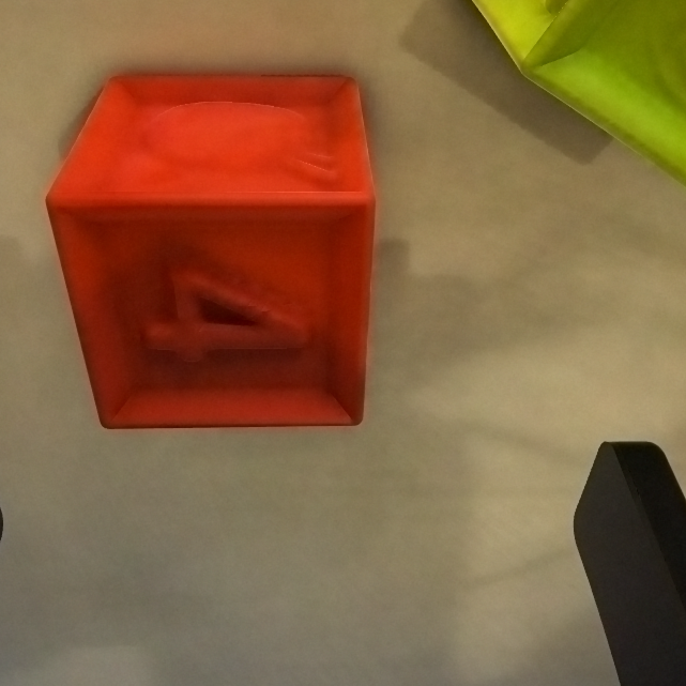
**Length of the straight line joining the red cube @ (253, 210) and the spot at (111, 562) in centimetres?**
19.6 cm

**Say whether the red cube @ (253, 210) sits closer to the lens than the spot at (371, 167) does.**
yes

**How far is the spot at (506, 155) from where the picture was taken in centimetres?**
18.0 cm

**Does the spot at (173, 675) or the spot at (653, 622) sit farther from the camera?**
the spot at (173, 675)

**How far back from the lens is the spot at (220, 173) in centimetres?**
13.6 cm

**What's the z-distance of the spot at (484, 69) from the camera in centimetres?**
16.7 cm

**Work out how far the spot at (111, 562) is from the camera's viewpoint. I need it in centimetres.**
27.6 cm

